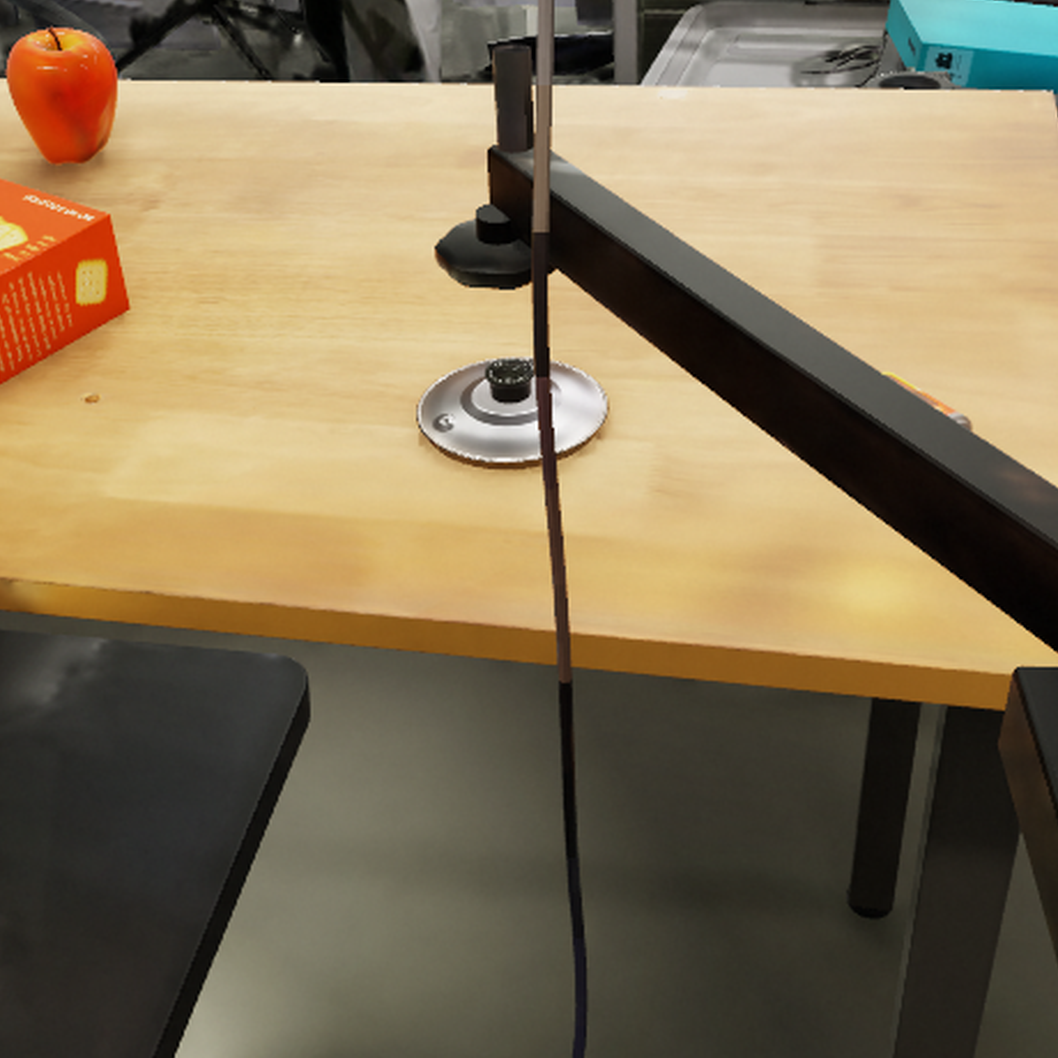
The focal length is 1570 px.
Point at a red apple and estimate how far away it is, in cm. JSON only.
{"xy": [63, 88], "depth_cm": 104.5}
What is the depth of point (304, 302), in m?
0.91
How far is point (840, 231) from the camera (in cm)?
92.6
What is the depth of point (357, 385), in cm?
82.9
